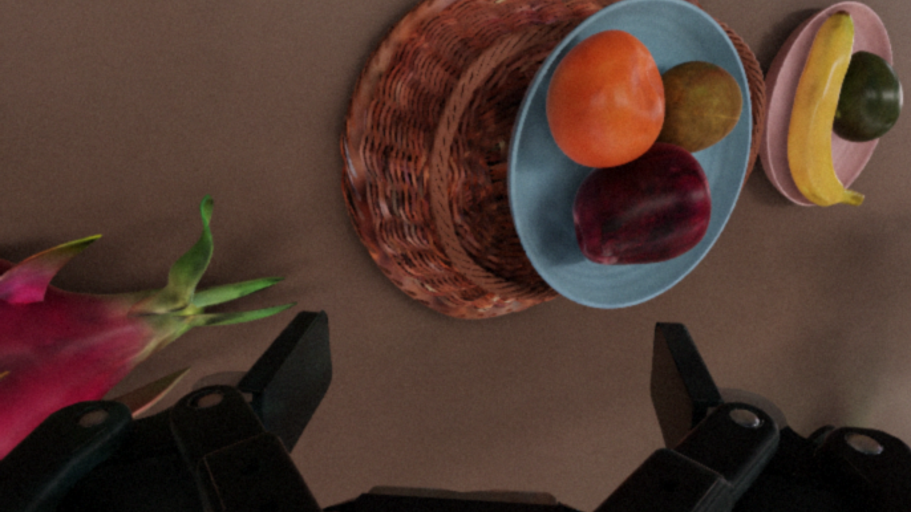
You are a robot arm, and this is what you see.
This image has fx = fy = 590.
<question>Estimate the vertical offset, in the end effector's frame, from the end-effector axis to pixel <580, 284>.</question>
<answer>79 mm down.</answer>
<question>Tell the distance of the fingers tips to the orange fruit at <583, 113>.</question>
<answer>About 173 mm.</answer>
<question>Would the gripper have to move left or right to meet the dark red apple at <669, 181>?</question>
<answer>Right.</answer>
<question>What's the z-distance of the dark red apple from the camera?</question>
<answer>About 335 mm.</answer>
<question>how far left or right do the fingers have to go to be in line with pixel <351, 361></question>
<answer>117 mm to the left.</answer>
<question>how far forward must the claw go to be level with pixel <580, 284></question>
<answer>About 217 mm.</answer>
